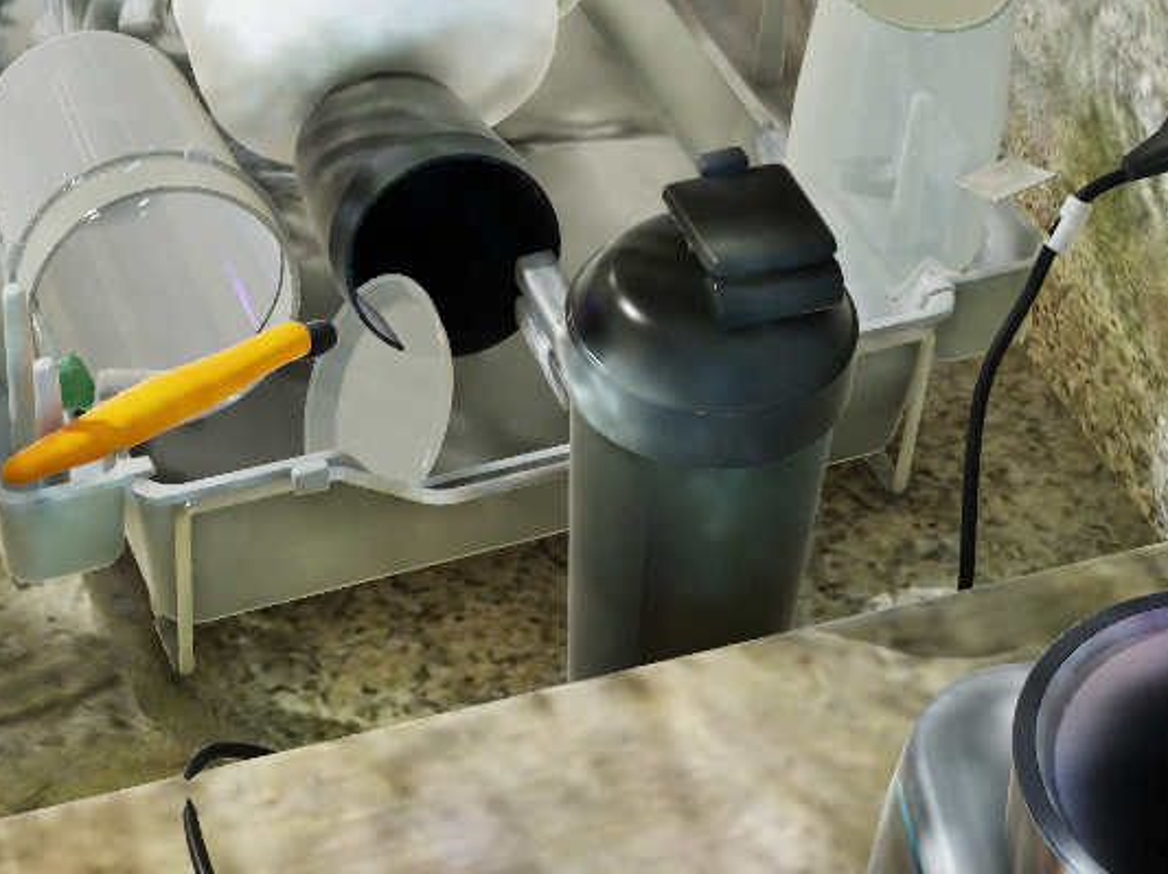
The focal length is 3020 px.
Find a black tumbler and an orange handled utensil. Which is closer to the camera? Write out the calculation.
Black tumbler: pixel (454, 180), depth ≈ 115.9 cm
Orange handled utensil: pixel (88, 437), depth ≈ 99.1 cm
Comparison: 99.1 < 115.9
Answer: orange handled utensil
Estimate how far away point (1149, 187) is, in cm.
107.9
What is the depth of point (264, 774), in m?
0.866
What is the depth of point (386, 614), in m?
1.078
